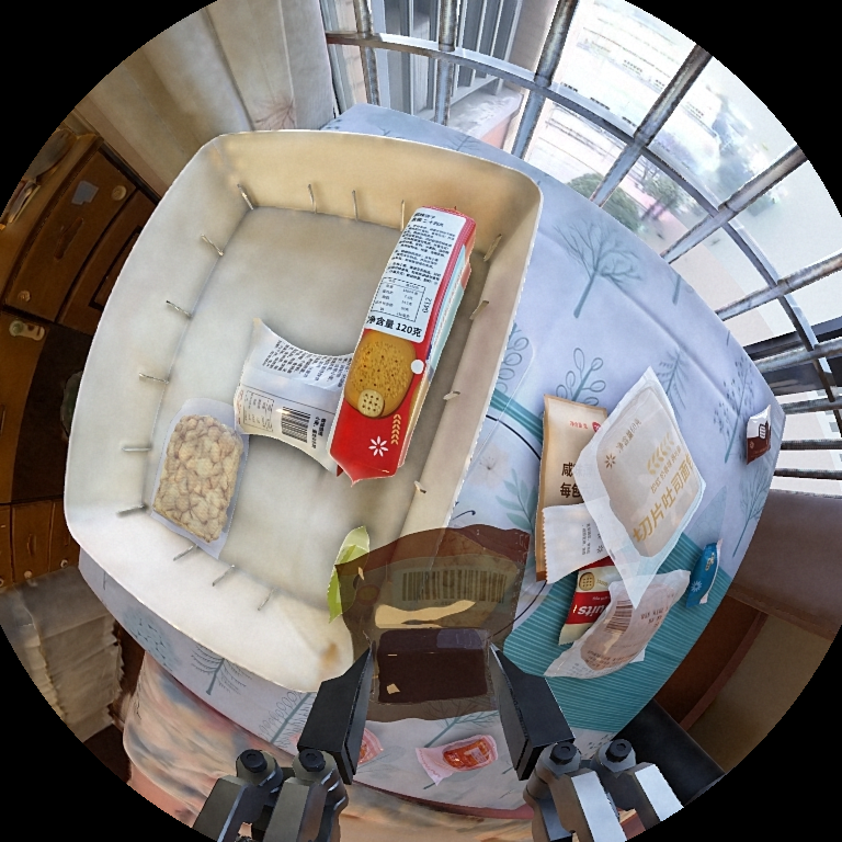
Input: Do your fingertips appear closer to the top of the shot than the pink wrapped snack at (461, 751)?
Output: Yes
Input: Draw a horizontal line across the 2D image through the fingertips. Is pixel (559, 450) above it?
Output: Yes
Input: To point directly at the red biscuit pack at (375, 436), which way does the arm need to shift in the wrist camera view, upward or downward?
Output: Up
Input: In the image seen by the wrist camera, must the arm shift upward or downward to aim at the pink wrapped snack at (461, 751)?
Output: Down
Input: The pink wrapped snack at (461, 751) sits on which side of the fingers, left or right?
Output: Right
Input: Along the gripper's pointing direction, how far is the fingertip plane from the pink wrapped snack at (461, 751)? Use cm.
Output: 8 cm
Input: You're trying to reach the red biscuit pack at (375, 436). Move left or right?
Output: Left
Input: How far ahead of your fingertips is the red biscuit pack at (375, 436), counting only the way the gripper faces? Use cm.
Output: 5 cm
